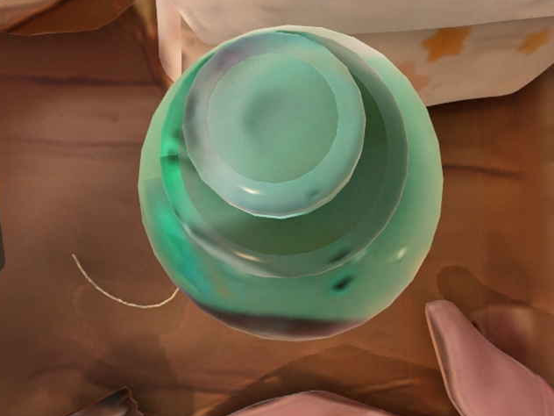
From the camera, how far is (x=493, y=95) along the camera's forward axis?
0.897 feet

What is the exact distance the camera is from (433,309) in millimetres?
261

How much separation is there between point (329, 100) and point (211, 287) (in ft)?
0.17

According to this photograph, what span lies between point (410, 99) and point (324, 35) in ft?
0.06

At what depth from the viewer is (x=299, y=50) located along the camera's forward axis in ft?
0.31

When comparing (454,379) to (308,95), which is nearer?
(308,95)

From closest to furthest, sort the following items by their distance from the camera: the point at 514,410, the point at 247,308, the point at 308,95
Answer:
the point at 308,95
the point at 247,308
the point at 514,410

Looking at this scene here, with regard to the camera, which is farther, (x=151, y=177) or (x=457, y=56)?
(x=457, y=56)

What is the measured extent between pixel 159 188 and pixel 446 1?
0.360 feet

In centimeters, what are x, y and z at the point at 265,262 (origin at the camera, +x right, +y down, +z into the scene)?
(-0.2, 0.7, 11.6)

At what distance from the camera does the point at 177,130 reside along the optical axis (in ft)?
0.39

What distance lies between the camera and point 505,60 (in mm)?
252

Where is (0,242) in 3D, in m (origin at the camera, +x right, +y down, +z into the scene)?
(-0.031, 0.004, 0.101)

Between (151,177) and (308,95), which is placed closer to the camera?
(308,95)

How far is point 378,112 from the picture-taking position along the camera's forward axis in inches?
4.59

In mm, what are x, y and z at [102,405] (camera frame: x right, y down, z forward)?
(-49, 56, 255)

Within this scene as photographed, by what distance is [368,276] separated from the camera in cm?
13.6

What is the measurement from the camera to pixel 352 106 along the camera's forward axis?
9.3 cm

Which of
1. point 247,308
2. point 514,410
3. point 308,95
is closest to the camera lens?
point 308,95

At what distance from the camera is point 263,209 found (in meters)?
0.09
